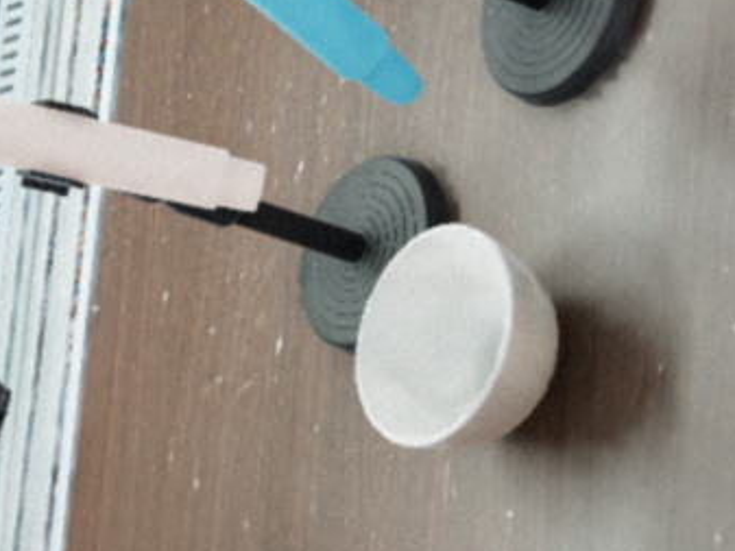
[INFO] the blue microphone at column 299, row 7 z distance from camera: 198 centimetres.
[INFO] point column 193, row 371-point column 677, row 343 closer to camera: Point column 677, row 343.
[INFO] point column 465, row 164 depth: 215 centimetres.
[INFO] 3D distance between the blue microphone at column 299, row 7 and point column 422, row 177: 20 centimetres.
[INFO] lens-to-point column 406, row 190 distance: 215 centimetres.
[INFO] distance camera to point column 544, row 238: 208 centimetres.
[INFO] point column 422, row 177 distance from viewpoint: 215 centimetres.
